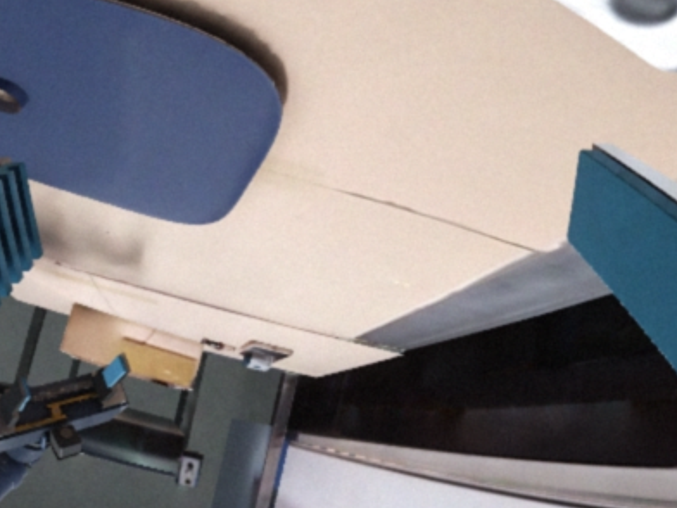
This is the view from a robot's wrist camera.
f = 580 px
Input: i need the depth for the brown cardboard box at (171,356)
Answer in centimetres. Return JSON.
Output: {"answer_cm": 110.2}
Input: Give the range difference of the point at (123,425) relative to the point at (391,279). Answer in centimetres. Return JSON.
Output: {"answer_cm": 65.7}
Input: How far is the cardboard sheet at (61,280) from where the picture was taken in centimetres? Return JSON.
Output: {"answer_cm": 82.8}
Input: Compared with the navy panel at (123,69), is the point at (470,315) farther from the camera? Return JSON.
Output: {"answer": true}
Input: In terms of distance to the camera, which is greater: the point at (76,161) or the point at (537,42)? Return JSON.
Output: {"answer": "point at (76,161)"}
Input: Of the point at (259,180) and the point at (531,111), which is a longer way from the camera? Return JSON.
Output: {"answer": "point at (259,180)"}
